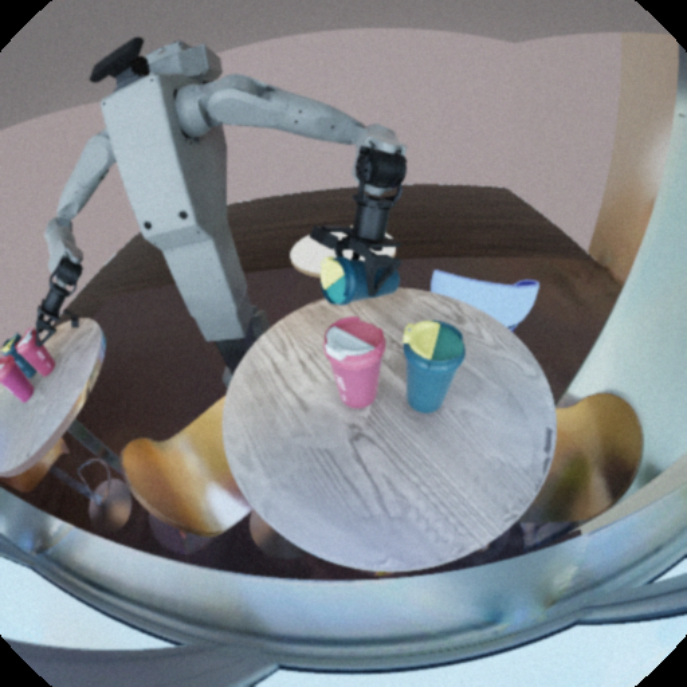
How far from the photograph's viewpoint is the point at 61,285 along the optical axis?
58.1 cm

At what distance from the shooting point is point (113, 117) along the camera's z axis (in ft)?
1.512

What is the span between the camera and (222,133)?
0.814 meters

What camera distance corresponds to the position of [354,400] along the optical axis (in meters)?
0.475

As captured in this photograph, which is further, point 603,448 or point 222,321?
point 222,321

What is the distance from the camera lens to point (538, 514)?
1.825 feet

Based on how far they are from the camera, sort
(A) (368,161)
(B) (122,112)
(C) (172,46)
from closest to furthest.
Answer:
1. (A) (368,161)
2. (B) (122,112)
3. (C) (172,46)

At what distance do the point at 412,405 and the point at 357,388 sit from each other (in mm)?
100

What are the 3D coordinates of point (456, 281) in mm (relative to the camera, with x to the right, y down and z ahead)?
(499, -274, 1285)

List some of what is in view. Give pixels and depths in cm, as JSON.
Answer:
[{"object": "dark teal cup", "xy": [393, 281], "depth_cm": 57.0}, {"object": "pink cup", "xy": [350, 385], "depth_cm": 44.5}]

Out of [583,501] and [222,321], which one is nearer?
[583,501]

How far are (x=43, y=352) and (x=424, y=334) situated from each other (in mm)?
979

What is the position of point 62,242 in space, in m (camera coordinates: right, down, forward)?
(-0.802, -0.289, 0.594)

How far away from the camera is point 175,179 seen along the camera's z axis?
608mm

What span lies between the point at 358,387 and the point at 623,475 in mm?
690

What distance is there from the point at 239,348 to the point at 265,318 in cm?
35.3

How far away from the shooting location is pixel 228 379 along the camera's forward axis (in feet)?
4.922

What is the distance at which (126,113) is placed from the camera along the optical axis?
0.464 metres
